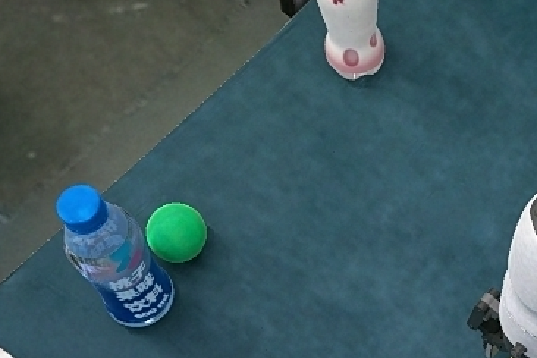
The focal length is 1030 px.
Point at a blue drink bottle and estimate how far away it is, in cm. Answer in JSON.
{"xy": [109, 267], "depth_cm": 94.4}
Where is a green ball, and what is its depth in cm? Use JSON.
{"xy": [181, 225], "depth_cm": 106.1}
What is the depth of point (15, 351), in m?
1.07
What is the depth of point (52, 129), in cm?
204.9
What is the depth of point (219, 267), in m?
1.11
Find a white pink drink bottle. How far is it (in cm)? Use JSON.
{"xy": [354, 40], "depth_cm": 113.0}
